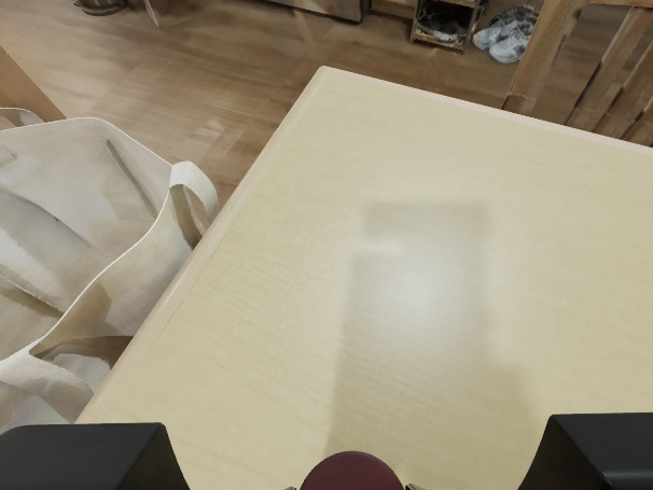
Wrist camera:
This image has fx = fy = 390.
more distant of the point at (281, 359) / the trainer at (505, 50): trainer at (505, 50)
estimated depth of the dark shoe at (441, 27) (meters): 1.719
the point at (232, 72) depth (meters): 1.727
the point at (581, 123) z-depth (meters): 0.592
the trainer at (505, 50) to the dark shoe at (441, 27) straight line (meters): 0.301
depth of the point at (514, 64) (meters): 1.706
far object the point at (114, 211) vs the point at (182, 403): point at (114, 211)
